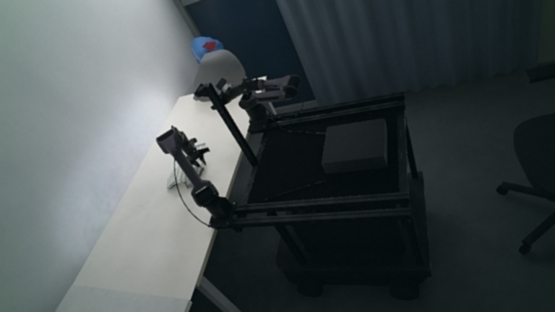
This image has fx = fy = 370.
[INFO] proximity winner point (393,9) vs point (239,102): point (239,102)
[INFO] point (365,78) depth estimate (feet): 9.3
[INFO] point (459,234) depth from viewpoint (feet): 6.5
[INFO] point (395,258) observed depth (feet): 5.8
